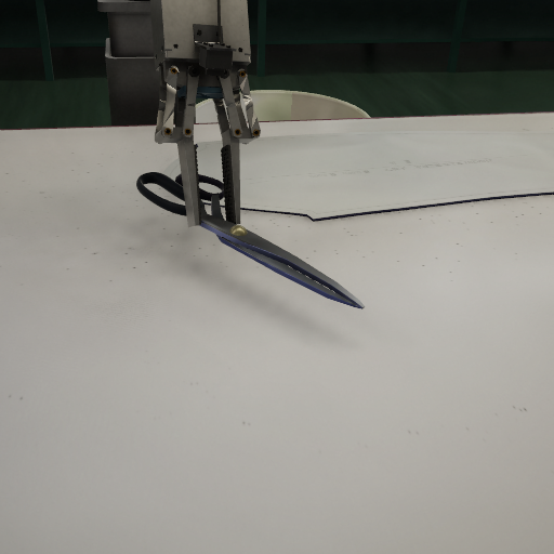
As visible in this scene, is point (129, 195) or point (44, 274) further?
point (129, 195)

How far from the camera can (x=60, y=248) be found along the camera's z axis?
2.371 feet

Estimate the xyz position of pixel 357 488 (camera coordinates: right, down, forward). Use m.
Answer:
(0.052, 0.138, 0.469)

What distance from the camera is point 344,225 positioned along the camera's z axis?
2.580 ft

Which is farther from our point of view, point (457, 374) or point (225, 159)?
point (225, 159)

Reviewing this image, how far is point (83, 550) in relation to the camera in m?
0.422

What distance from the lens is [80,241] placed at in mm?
735

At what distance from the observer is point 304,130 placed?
1.037 meters

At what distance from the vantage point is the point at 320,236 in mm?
763

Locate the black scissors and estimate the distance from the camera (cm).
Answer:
[227, 235], 64.3 cm

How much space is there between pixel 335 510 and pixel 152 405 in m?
0.159

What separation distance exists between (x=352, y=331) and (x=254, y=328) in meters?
0.084

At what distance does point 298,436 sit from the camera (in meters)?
0.508

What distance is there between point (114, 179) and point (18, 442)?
1.450 ft

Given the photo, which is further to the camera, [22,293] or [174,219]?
[174,219]

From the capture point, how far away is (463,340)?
2.010 ft

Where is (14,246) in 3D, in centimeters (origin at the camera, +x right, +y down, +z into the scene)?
(-26.3, -3.1, 72.3)

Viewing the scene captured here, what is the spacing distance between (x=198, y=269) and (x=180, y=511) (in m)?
0.291
